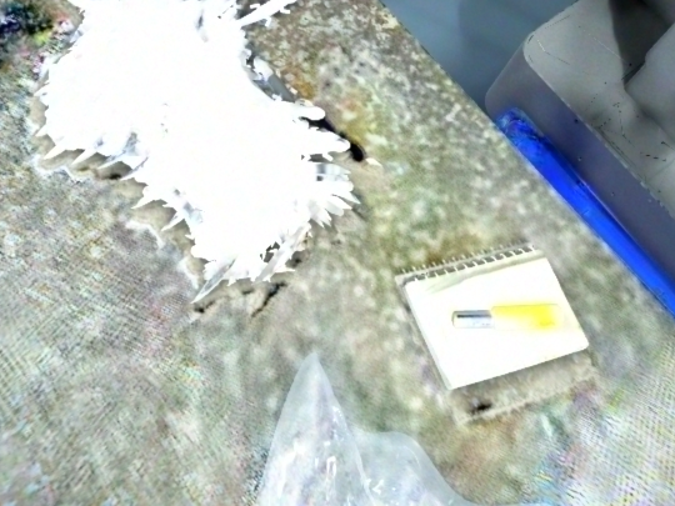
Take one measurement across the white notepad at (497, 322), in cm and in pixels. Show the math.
Physical size ≈ 10.5 cm
Edge pixels: (479, 264), (512, 370)
Size in the image = √((512 - 479)² + (370 - 264)²) = 111 px
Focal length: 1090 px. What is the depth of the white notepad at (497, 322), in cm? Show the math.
Depth = focal length × physical size / size in the image = 1090 × 10.5 / 111 = 103.1 cm
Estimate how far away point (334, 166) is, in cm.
106.0
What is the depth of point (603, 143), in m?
1.761
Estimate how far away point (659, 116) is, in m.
1.786
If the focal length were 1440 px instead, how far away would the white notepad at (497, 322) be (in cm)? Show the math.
Depth = focal length × physical size / size in the image = 1440 × 10.5 / 111 = 136.2 cm
